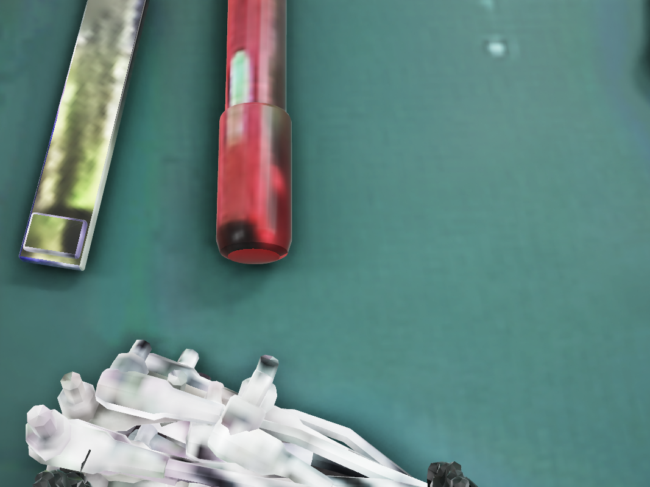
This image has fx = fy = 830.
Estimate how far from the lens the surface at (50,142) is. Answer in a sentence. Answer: In camera coordinates, the surface at (50,142) has a depth of 217 millimetres.
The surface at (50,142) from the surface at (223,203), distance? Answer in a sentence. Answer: Between the surface at (50,142) and the surface at (223,203), the distance is 50 millimetres.
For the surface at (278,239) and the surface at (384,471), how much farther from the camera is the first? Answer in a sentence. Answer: The difference in camera distance, the surface at (278,239) minus the surface at (384,471), is 27 millimetres.
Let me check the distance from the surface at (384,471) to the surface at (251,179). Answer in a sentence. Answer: Measured point to point, the surface at (384,471) and the surface at (251,179) are 76 millimetres apart.
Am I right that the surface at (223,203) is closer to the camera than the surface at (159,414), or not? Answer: nope
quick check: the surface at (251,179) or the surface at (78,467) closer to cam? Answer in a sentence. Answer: Of the surface at (251,179) and the surface at (78,467), the one in front from the camera's view is the surface at (78,467).
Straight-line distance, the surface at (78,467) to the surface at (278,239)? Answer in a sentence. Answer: The 3D distance between the surface at (78,467) and the surface at (278,239) comes to 71 millimetres.
